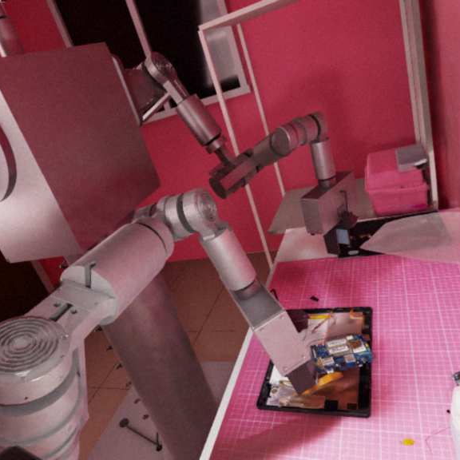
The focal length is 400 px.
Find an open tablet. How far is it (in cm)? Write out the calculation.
Location: (335, 388)
Edge pixels: (262, 386), (371, 390)
Size in the image = √((371 − 262)² + (390 − 386)²) = 109 px
True size ≈ 17.0 cm
Distance from the camera = focal length × true size / size in the image = 400 × 17.0 / 109 = 62.4 cm
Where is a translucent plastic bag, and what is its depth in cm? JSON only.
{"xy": [450, 243], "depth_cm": 80.6}
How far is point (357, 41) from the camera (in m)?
1.946
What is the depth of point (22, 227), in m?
0.634
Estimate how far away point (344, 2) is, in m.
1.889
